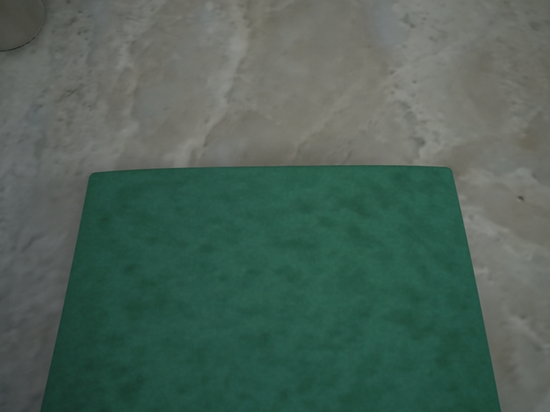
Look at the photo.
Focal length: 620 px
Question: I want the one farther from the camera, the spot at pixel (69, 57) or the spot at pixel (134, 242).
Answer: The spot at pixel (69, 57)

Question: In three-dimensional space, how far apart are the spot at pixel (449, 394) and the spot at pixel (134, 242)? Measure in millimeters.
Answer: 58 millimetres

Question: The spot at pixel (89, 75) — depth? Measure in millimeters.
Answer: 180 millimetres

